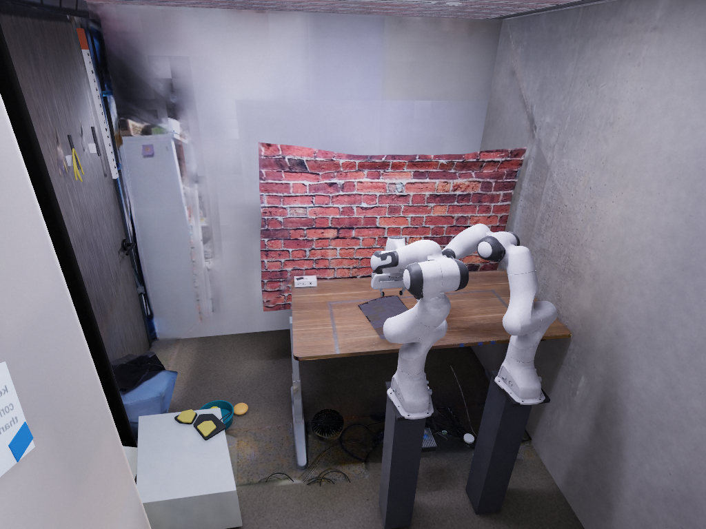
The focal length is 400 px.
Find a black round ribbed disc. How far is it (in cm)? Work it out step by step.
Location: (325, 427)
Opposite edges: (311, 425), (344, 425)
Apparent span = 344 - 311 = 33 px
Real span ~ 20.5 cm
Depth = focal length * real span / apparent span = 400 * 20.5 / 33 = 248.5 cm
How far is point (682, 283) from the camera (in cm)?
155.1
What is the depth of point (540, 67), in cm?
239.7
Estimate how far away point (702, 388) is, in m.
1.480
